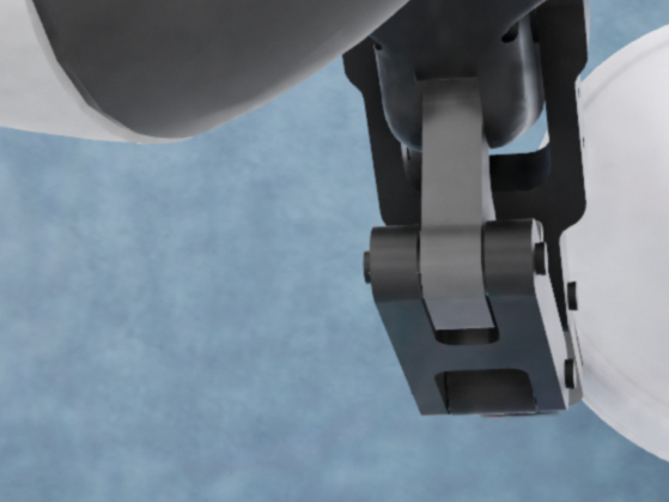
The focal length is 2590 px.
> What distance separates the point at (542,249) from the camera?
381 mm.
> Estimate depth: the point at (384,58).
386 mm.
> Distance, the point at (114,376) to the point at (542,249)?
227 mm.
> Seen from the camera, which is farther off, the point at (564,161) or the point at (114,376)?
The point at (114,376).
